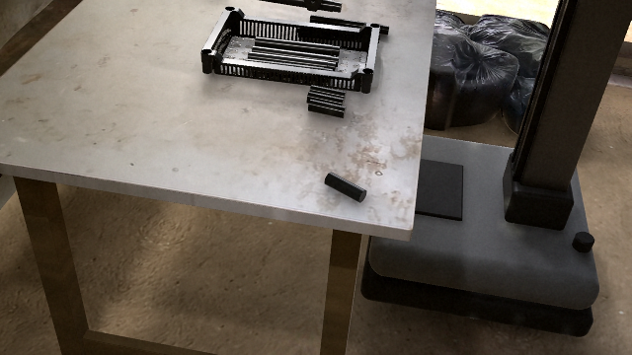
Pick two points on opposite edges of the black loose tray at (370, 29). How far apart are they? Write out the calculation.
True span ~ 25.7 cm
Edges: (208, 38), (376, 59)
Apparent span = sqrt((376 - 208)**2 + (59 - 38)**2) = 169 px
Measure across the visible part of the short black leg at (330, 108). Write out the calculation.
True span ~ 5.5 cm
Edges: (308, 104), (345, 112)
Apparent span = sqrt((345 - 308)**2 + (112 - 104)**2) = 38 px
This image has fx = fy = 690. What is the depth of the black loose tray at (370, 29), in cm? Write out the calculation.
Distance from the camera = focal length * true span / apparent span = 690 * 25.7 / 169 = 104.9 cm
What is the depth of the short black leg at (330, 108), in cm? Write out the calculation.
Distance from the camera = focal length * true span / apparent span = 690 * 5.5 / 38 = 99.9 cm
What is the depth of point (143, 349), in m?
1.198
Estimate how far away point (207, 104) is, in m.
0.991
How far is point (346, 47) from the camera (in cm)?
114.1
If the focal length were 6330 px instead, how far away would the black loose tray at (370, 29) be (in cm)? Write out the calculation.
Distance from the camera = focal length * true span / apparent span = 6330 * 25.7 / 169 = 962.6 cm
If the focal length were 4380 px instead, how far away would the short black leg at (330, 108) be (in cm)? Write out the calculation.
Distance from the camera = focal length * true span / apparent span = 4380 * 5.5 / 38 = 633.9 cm
